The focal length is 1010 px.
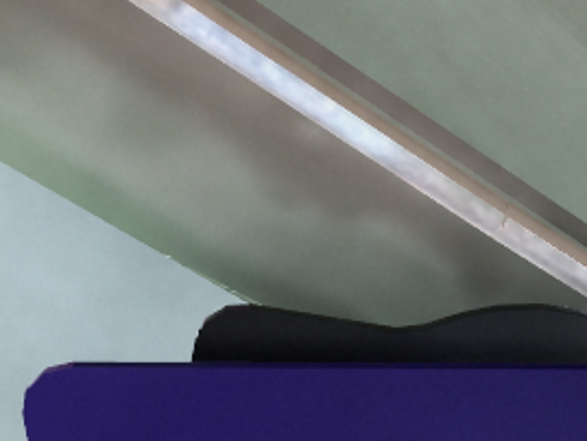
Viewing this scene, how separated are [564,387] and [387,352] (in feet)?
0.059

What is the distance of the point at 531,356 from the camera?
0.334 feet

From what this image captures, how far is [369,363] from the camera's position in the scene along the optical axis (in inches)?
3.98

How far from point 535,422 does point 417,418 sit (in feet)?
0.040

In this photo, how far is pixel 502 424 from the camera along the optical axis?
0.103 meters

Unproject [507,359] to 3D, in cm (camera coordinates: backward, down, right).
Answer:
(-10.2, 1.4, 2.2)

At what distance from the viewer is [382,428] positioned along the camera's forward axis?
0.104 metres

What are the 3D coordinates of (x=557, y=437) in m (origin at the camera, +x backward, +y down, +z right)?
(-0.104, 0.023, 0.027)

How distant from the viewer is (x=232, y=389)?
0.102m

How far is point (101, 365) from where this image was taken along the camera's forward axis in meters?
0.102

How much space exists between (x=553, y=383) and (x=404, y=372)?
0.015 m

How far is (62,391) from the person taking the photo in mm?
104

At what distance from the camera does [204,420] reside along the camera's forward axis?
0.105m

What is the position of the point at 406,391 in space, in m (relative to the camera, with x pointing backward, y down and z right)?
(-0.102, 0.017, 0.011)

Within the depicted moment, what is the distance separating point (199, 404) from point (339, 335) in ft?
0.053

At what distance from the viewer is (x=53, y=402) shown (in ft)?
0.342

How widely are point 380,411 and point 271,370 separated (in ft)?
0.040
